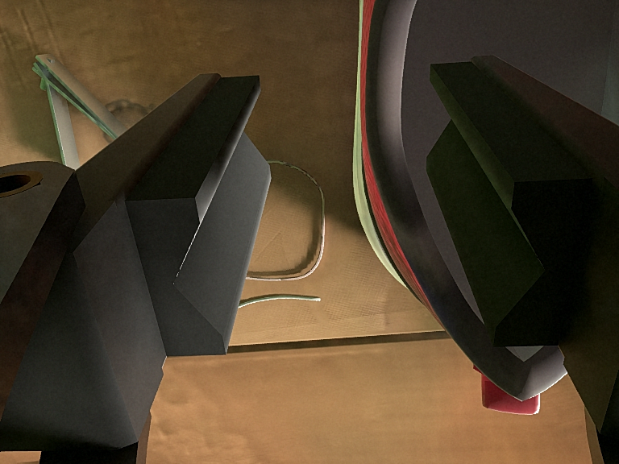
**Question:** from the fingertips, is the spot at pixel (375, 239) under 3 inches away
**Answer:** No.

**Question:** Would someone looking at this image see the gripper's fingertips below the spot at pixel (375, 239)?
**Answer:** No.

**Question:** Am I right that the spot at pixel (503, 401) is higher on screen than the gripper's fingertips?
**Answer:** No.

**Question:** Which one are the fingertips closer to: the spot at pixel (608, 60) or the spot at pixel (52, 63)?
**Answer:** The spot at pixel (608, 60).

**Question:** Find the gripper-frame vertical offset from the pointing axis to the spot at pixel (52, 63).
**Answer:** 0.7 inches down.

